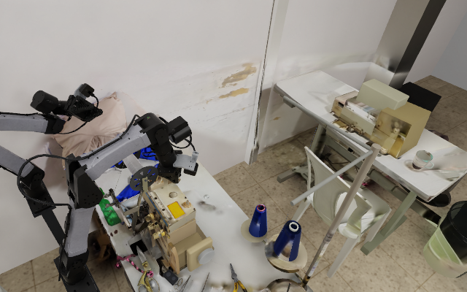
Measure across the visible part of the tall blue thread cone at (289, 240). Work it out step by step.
Real size ≈ 7.9 cm
Endpoints: (276, 238), (299, 242)
Size in pixels = √((299 − 276)² + (242 − 238)²) = 23 px
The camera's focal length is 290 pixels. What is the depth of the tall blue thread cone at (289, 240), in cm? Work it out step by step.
Distance from the camera = focal length × real size ÷ size in pixels = 290 × 7.9 ÷ 23 = 99.6 cm
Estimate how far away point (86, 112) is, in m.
1.122
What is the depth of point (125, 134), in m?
0.798
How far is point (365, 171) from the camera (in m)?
0.630
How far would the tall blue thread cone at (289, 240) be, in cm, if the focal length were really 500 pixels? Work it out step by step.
Distance from the camera = focal length × real size ÷ size in pixels = 500 × 7.9 ÷ 23 = 171.7 cm
